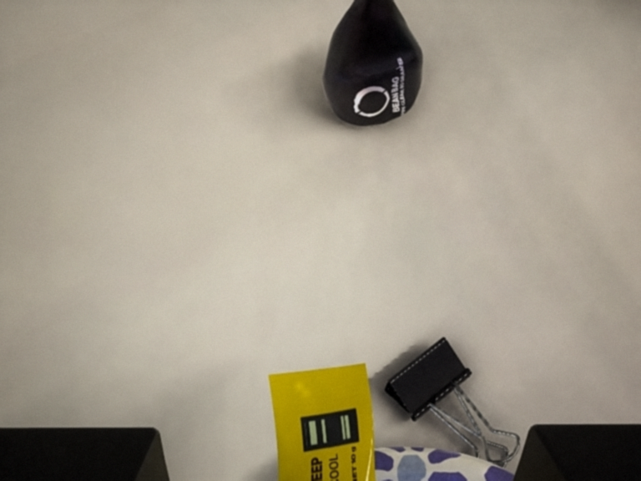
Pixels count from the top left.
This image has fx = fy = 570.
Q1. distance camera the yellow packet seen at <339, 420>
A1. 16.6 centimetres.

Q2. distance camera the black binder clip seen at <442, 367>
A2. 24.5 centimetres.

Q3. distance camera the spot at pixel <466, 377>
A3. 24.4 centimetres.

Q4. distance camera the spot at pixel <488, 456>
A4. 21.7 centimetres.

